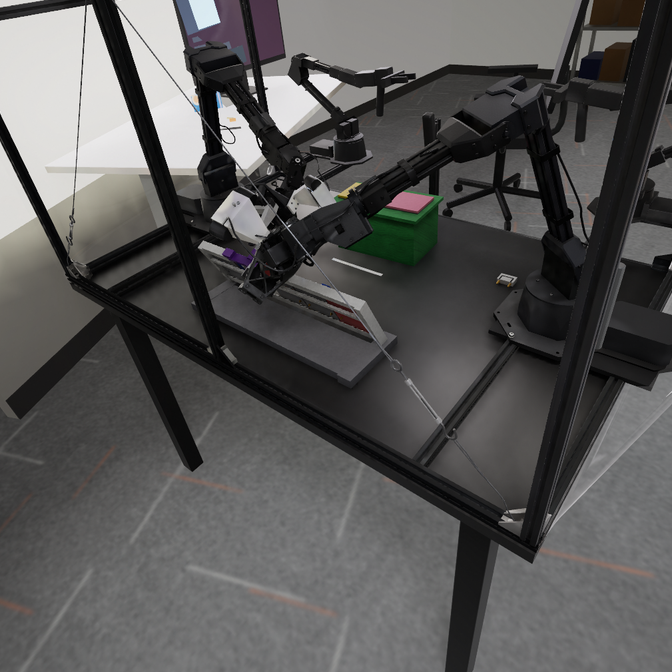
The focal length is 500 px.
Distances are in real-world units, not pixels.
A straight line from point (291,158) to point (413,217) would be 29 cm long.
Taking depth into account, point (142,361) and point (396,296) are 75 cm apart.
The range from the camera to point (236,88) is 106 cm.
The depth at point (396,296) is 107 cm.
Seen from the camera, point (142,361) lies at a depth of 137 cm.
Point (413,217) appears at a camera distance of 108 cm.
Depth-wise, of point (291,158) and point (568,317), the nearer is point (568,317).
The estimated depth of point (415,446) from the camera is 76 cm.
